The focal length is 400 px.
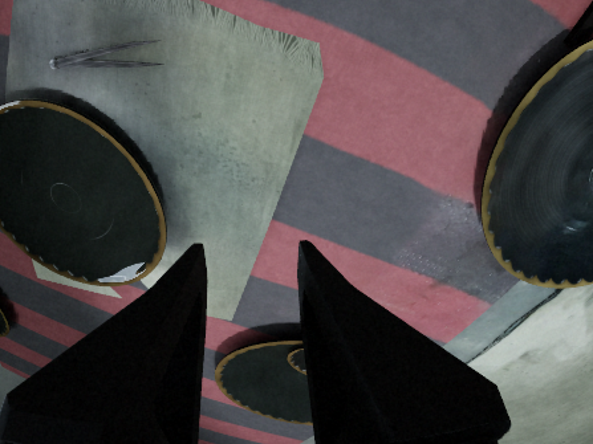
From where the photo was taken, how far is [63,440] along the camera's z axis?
0.038 metres

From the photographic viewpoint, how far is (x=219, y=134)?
390 millimetres

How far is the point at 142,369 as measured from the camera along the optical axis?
55 mm

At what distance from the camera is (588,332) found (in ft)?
1.839

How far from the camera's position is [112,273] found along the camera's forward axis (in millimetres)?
527

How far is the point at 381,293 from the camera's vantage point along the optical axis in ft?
1.733

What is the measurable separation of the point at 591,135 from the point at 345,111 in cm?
27.0

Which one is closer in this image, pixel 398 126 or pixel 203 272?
pixel 203 272

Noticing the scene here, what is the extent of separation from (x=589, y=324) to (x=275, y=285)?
1.791 feet

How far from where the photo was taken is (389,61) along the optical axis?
0.329 m

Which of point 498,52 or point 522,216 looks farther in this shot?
point 522,216

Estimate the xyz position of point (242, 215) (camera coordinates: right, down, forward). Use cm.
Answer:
(-6.2, -0.8, 45.4)

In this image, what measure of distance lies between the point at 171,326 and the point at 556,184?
1.468 ft

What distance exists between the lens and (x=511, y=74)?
0.320 meters

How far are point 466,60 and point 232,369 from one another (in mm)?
586

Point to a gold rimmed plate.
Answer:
(84,215)

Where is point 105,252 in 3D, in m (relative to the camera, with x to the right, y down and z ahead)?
(-0.266, 0.043, 0.510)

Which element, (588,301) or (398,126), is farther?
(588,301)
